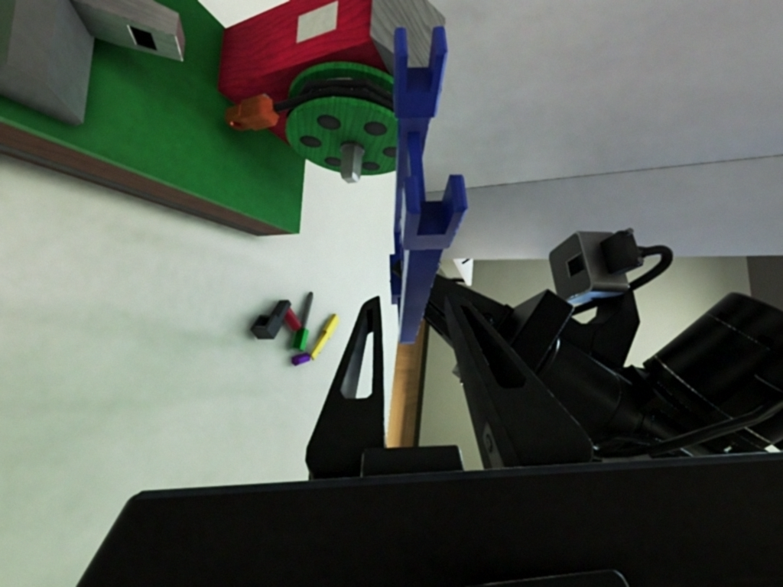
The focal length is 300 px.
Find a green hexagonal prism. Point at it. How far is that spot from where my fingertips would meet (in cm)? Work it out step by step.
Where the fingertips would meet: pixel (414, 307), depth ≈ 12.5 cm
Green hexagonal prism: pixel (302, 336), depth ≈ 33.4 cm
Forward = object depth − fingertip depth = 33.4 − 12.5 = 20.9 cm
Right of the fingertips ≈ -10.8 cm
Down from the fingertips ≈ 4.2 cm
Distance = √(forward² + right² + down²) = √(20.9² + (-10.8)² + 4.2²) = 23.9 cm
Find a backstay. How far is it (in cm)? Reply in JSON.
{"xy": [423, 222], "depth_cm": 7.9}
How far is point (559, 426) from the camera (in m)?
0.065
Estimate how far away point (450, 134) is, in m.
0.530
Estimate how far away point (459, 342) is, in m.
0.104
